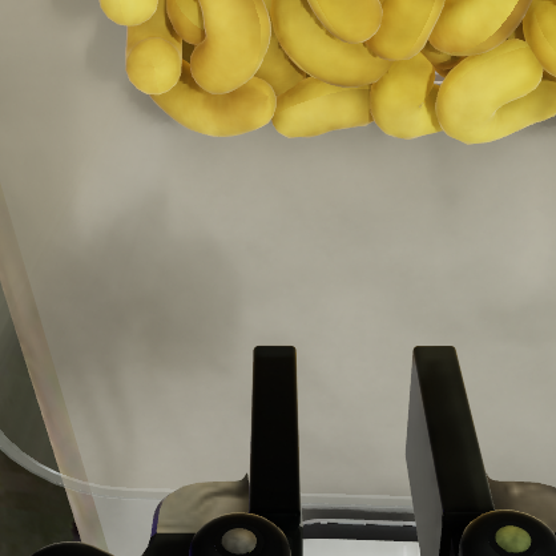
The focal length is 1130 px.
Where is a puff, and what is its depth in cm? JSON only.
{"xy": [241, 52], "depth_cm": 25.1}
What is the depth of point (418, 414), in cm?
16.4
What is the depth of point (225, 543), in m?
0.13
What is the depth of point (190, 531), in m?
0.14
